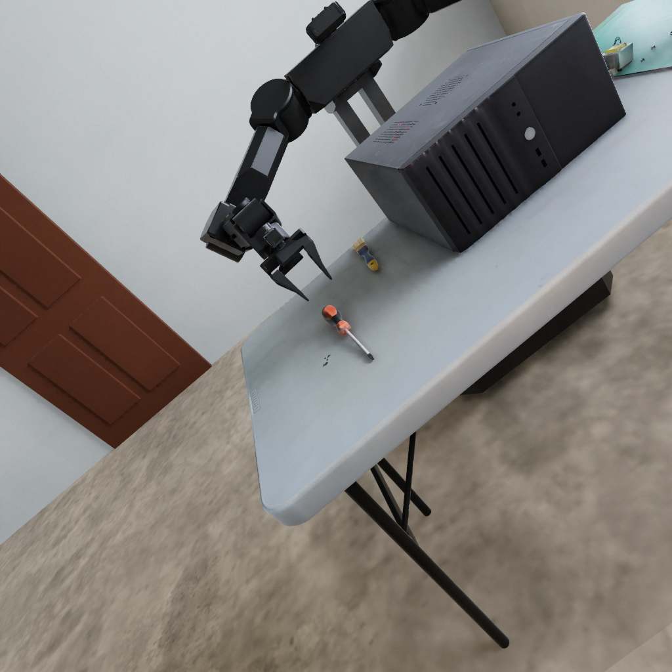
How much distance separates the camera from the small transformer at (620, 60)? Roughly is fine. 0.9m.
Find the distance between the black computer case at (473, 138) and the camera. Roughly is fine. 0.8m.
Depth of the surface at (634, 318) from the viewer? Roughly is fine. 1.4m.
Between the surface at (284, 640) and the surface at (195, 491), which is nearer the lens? The surface at (284, 640).
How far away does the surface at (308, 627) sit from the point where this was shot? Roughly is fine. 1.4m.
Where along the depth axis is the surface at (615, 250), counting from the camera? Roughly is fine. 0.6m.
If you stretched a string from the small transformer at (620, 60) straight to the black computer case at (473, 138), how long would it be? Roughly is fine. 0.4m.
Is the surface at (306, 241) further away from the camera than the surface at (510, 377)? No.
